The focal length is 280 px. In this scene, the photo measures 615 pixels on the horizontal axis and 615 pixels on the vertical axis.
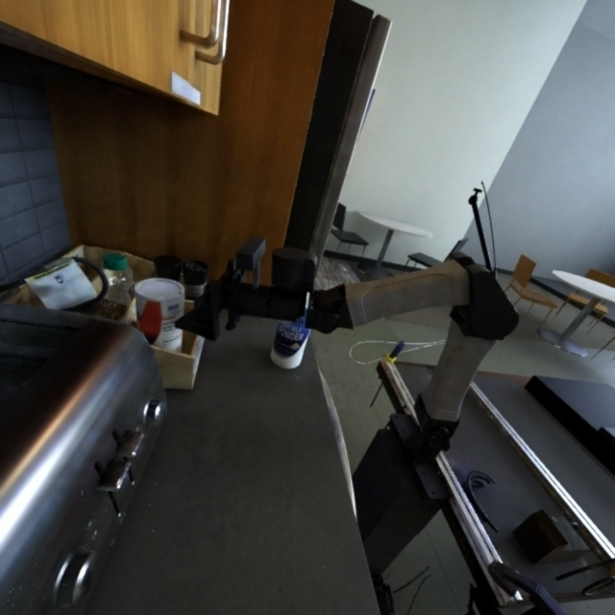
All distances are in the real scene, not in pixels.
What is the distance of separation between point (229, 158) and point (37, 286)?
0.423 m

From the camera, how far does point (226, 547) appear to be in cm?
36.5

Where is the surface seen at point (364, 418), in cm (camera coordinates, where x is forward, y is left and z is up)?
(173.0, -34.8, -67.5)

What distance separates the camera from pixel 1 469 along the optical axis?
208mm

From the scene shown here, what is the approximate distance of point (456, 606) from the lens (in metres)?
1.059

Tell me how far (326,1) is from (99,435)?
0.758 meters

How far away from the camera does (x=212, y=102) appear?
0.490 m

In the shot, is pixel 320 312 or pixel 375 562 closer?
pixel 320 312

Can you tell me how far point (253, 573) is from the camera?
13.76 inches

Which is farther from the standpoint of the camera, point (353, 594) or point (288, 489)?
point (288, 489)

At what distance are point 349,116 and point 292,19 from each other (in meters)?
0.699

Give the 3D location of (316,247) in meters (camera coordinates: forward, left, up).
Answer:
(1.412, -0.045, 0.298)

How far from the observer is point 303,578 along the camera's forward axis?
0.357m

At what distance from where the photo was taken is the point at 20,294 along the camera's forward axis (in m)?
0.482

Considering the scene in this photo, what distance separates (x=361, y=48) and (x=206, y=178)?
0.880m

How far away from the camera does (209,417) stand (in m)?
0.517

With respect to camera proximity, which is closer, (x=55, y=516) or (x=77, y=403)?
(x=55, y=516)

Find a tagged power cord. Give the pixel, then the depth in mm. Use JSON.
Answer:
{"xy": [57, 282], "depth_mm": 423}
